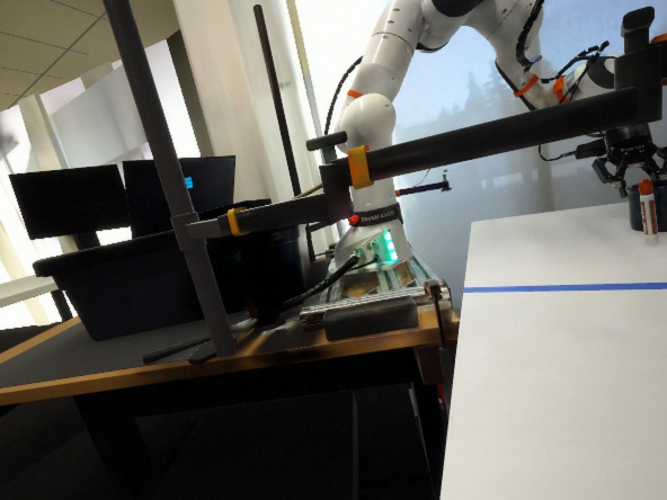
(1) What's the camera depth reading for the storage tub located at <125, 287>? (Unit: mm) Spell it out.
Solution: six hundred eighty-five millimetres
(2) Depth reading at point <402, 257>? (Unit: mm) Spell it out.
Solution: seven hundred three millimetres
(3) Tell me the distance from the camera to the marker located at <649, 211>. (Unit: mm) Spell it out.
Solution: five hundred thirty-five millimetres
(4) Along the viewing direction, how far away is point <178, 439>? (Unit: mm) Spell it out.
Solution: one thousand two hundred fifteen millimetres
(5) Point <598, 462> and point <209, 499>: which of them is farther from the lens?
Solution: point <209, 499>
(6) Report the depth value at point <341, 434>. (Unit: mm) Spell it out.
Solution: nine hundred thirty-nine millimetres
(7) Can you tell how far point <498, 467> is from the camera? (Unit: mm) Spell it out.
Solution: two hundred twenty-eight millimetres
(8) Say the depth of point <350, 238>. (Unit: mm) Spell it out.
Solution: seven hundred eleven millimetres
